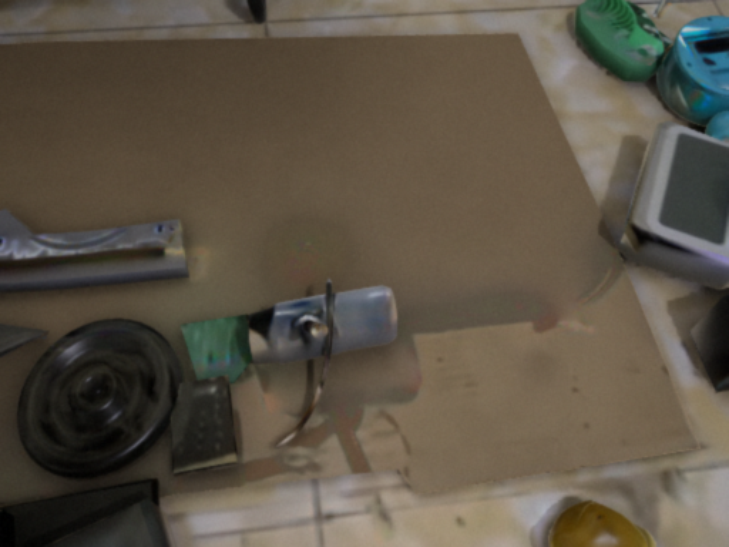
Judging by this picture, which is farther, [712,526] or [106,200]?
[106,200]

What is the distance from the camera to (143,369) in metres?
0.496

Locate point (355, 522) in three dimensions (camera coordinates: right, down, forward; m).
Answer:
(-0.006, 0.168, 0.465)

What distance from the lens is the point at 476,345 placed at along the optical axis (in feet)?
1.743

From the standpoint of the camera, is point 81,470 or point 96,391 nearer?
point 81,470

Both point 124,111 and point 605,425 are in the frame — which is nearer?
point 605,425

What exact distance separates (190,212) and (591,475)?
37.4 cm

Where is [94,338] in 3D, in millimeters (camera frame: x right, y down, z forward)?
(-196, 47, 500)

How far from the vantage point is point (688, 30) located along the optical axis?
658mm

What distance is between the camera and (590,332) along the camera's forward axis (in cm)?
54.2

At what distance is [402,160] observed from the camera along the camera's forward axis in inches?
24.41

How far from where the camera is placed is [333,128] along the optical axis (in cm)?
63.4

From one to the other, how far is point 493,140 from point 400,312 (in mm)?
203

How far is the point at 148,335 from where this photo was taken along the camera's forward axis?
19.79 inches

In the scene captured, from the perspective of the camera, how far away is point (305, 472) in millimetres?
475

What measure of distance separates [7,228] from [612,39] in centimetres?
58.5

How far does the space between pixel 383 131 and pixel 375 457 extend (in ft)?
0.991
